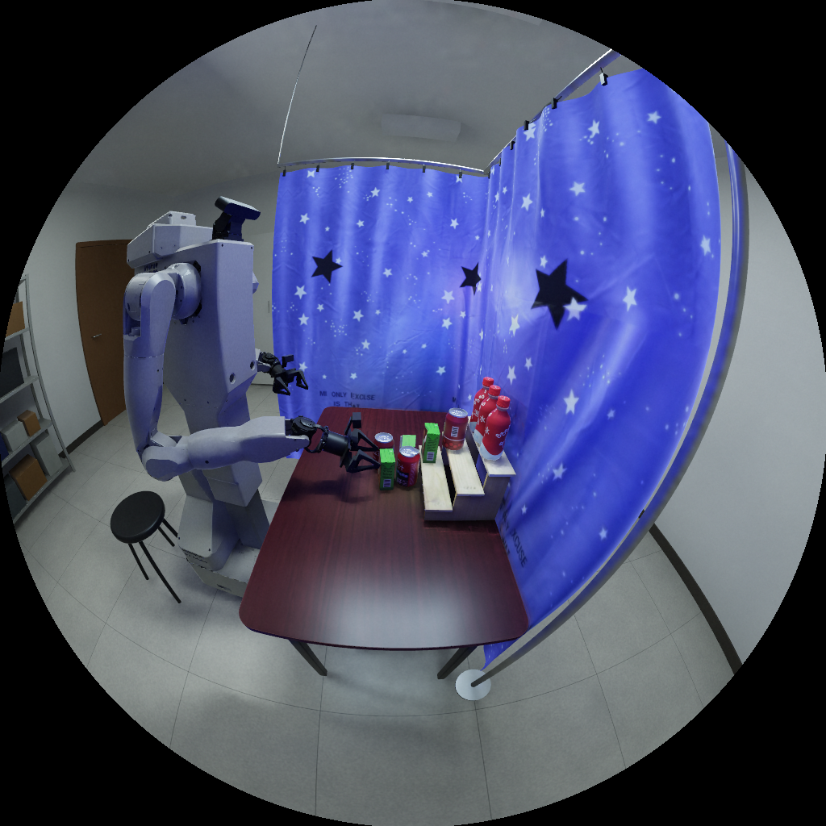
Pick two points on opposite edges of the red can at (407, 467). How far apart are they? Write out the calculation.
Actual span: about 12.2 cm
Edges: (406, 487), (409, 446)
Span in pixels = sqrt((409 - 406)^2 + (487 - 446)^2) = 41 px
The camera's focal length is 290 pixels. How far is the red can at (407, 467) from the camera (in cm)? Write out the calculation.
Distance = focal length * actual span / span in pixels = 290 * 12.2 / 41 = 86.3 cm
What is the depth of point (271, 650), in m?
0.808
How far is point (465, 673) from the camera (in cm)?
81.4
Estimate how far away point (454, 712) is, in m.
0.658
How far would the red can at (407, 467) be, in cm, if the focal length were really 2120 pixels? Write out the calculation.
Distance = focal length * actual span / span in pixels = 2120 * 12.2 / 41 = 630.8 cm
